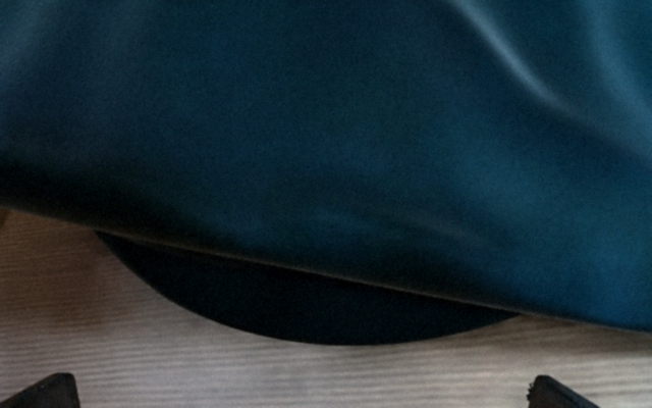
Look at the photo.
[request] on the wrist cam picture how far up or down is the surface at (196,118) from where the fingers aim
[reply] 5.0 centimeters up.
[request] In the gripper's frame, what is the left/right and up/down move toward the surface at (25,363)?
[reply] It's 9.7 centimeters left and 3.5 centimeters down in the gripper's frame.
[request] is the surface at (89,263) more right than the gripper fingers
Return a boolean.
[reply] False
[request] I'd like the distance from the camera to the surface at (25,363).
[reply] That's 15.6 centimeters.
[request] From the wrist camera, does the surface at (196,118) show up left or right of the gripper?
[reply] Left, that's it.
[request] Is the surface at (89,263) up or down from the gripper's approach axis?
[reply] In the gripper frame, pointing straight at the surface at (89,263) requires the gripper to move down.
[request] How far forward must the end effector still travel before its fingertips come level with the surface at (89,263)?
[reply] Approx. 8.5 centimeters.
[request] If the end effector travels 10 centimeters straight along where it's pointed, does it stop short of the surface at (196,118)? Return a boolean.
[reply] False
